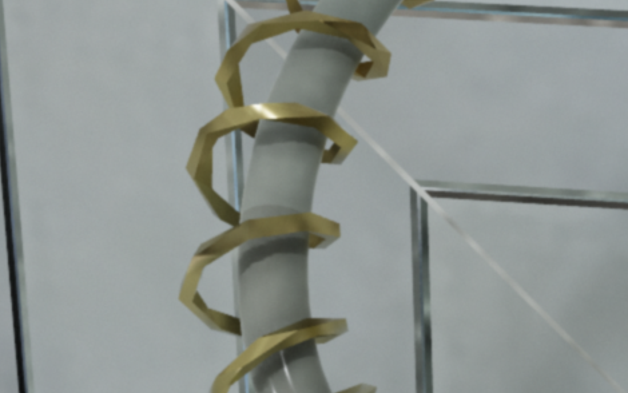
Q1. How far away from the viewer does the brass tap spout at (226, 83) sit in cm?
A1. Looks like 59.0 centimeters.

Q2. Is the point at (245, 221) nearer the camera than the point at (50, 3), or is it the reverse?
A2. Pretty sure it's the point at (245, 221).

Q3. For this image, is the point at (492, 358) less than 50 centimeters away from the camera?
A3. No.

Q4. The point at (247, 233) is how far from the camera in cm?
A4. Looks like 56.0 centimeters.

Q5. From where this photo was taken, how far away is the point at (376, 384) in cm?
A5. Roughly 84.7 centimeters from the viewpoint.

